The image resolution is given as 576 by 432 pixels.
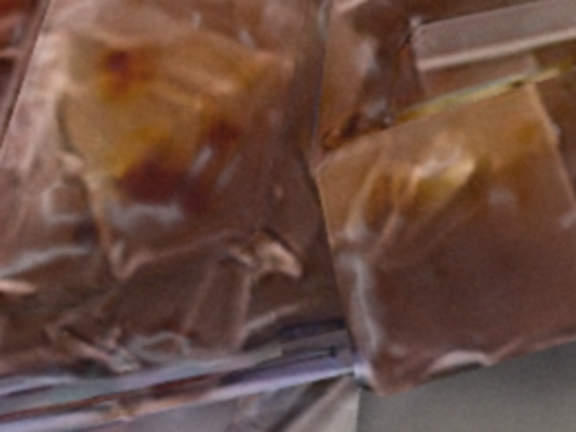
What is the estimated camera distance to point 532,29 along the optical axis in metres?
0.331

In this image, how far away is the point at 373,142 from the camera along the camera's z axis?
33.0 cm

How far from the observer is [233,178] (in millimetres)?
342

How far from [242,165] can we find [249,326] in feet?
0.148

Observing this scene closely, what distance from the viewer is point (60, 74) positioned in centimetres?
34.5

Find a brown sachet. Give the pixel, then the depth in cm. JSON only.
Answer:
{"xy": [481, 198], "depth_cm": 32.8}

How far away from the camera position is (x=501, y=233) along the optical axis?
0.328 meters

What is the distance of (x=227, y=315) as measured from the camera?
34.4 centimetres

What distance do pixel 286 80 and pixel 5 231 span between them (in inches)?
3.47

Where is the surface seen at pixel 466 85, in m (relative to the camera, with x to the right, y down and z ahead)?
(0.050, -0.036, 0.334)

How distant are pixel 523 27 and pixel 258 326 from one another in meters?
0.112

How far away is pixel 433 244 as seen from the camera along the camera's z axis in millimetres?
327

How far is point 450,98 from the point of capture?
334 mm

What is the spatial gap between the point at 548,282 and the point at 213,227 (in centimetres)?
9.4

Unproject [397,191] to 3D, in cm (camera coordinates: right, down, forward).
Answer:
(3.0, -0.7, 32.7)
